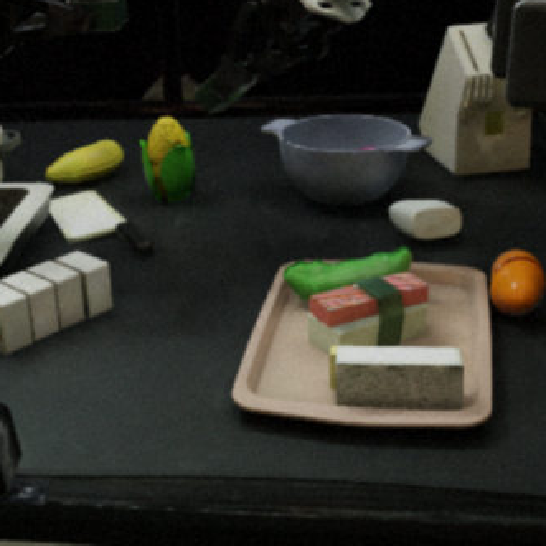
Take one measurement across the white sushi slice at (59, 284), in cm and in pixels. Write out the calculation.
Actual size ~ 5.0 cm
Edge pixels: (46, 262), (81, 321)
Size in pixels = sqrt((81 - 46)**2 + (321 - 262)**2) = 69 px
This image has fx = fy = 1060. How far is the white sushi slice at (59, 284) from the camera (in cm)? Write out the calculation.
Distance = focal length * actual size / size in pixels = 1060 * 5.0 / 69 = 76.8 cm
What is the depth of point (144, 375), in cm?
68.2
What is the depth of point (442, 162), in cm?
101.8
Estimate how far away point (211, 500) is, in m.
0.555
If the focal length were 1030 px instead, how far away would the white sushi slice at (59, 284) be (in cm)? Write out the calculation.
Distance = focal length * actual size / size in pixels = 1030 * 5.0 / 69 = 74.6 cm
